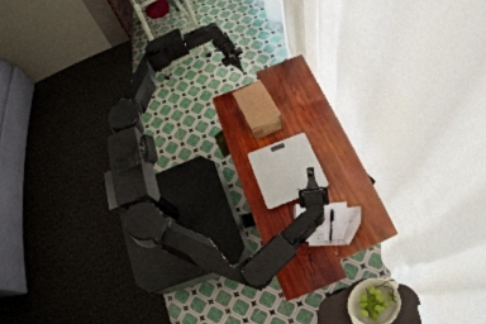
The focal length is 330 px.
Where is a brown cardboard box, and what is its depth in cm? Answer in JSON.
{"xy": [256, 101], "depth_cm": 139.5}
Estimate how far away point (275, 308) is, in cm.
151.8
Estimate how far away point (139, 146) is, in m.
0.936
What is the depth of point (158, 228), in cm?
86.3
